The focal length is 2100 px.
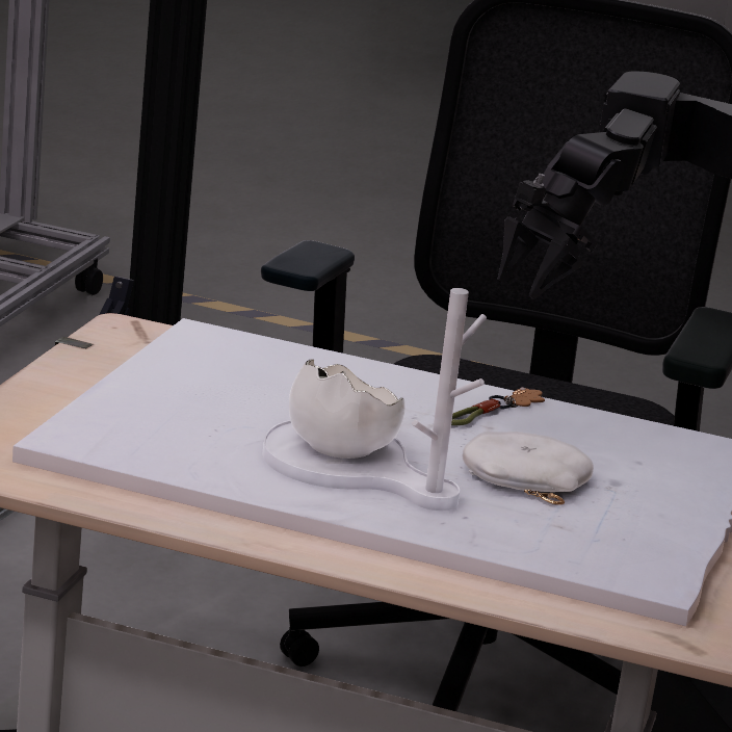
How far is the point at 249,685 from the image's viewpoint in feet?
8.178

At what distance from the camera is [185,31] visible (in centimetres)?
387.4

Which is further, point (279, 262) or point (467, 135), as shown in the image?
point (467, 135)

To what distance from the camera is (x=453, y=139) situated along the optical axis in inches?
130.07

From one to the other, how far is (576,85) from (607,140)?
2.191 feet

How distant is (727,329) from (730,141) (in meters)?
0.258

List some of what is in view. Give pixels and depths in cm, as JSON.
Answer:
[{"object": "white peg stand", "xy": [387, 461], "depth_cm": 245.4}, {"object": "white eggshell shaped bowl", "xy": [376, 413], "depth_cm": 239.7}, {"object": "white plush pouch", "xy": [499, 467], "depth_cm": 243.1}, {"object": "green loop keychain", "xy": [521, 394], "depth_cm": 271.9}]

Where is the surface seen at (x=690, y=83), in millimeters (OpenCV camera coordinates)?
(496, -431, 3208)

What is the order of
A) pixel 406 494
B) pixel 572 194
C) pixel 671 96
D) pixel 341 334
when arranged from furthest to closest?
pixel 341 334 > pixel 671 96 > pixel 572 194 > pixel 406 494

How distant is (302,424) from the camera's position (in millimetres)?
2421

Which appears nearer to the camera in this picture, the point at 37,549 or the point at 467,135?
the point at 37,549

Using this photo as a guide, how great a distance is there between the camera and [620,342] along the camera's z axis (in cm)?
331.2

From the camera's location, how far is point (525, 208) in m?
2.532

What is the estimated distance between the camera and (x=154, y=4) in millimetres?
3881

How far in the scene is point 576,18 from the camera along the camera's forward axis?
3253 millimetres

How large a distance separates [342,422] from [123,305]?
1.649 meters

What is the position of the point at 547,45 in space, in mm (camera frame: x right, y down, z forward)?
(282, -499, 3270)

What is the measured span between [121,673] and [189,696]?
9.0 cm
